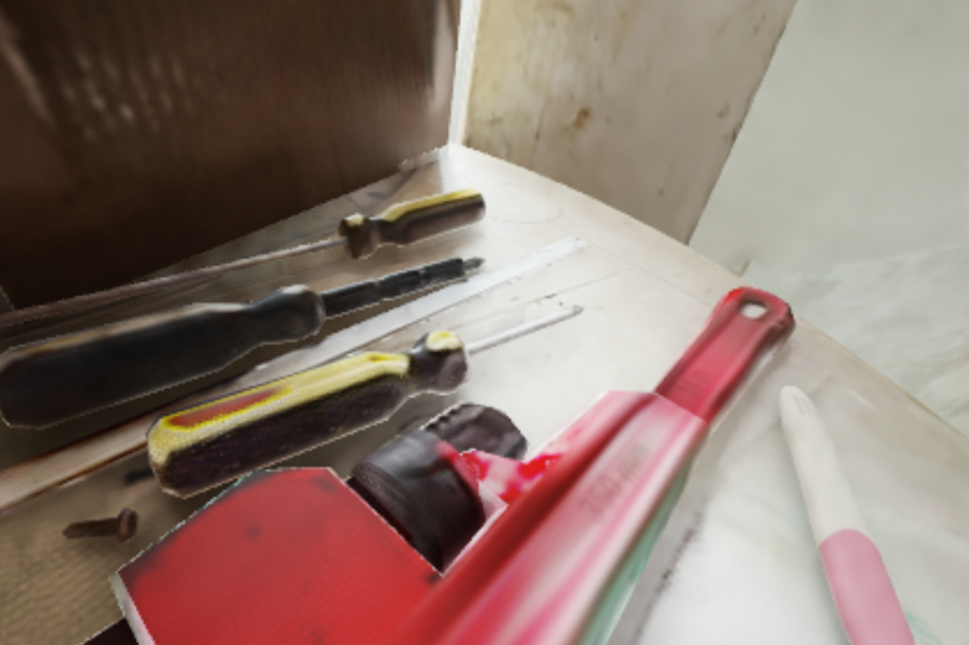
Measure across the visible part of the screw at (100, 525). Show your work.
Physical span ≈ 1.5 cm
Opposite edges: (67, 525), (138, 525)
Span in pixels = 138 - 67 = 71 px
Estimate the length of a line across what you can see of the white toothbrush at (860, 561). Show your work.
Physical span ≈ 1.4 cm
Opposite edges: (825, 576), (881, 553)
Span in pixels = √((881 - 825)² + (576 - 553)²) = 61 px
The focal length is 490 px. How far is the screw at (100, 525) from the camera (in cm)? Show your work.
Depth = focal length × physical span / span in pixels = 490 × 1.5 / 71 = 10.4 cm
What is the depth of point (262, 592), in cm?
7.8
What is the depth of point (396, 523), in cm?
9.7
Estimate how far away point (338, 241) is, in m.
0.212
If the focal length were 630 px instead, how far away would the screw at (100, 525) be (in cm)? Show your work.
Depth = focal length × physical span / span in pixels = 630 × 1.5 / 71 = 13.3 cm
